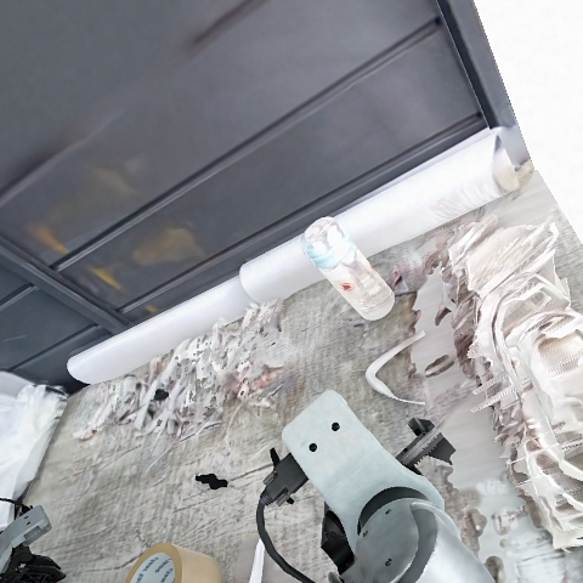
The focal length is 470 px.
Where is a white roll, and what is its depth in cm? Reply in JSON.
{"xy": [401, 202], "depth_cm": 76.7}
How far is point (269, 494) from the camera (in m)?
0.31
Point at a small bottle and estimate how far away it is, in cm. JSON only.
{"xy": [367, 292], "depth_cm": 71.9}
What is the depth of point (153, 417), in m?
0.94
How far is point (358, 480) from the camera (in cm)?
29.0
